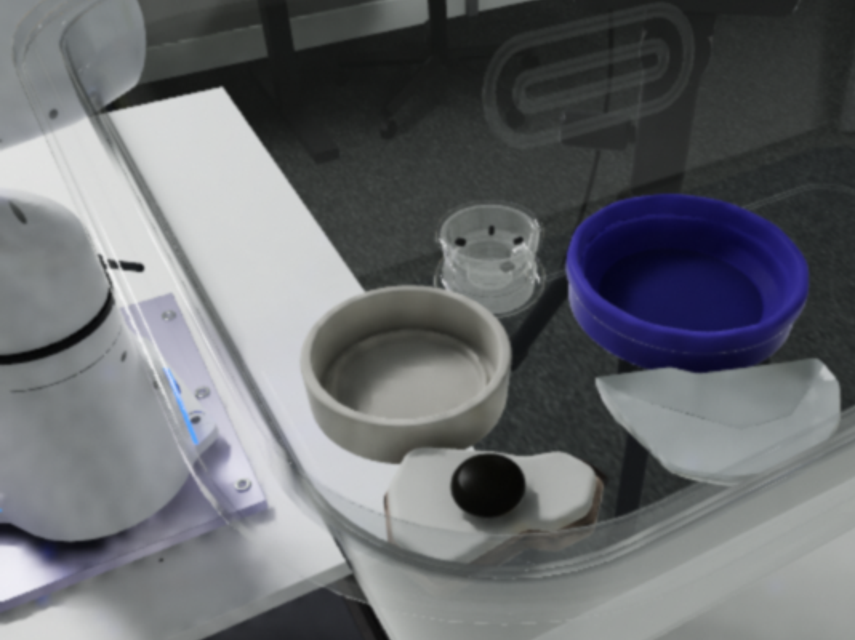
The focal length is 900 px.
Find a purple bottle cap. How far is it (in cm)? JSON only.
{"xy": [730, 304], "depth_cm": 15.3}
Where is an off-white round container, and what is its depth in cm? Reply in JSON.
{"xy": [377, 383], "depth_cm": 13.8}
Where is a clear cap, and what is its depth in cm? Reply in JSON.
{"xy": [506, 280], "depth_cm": 14.7}
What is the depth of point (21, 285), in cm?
53.2
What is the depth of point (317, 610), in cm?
125.2
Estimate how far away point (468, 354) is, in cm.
14.2
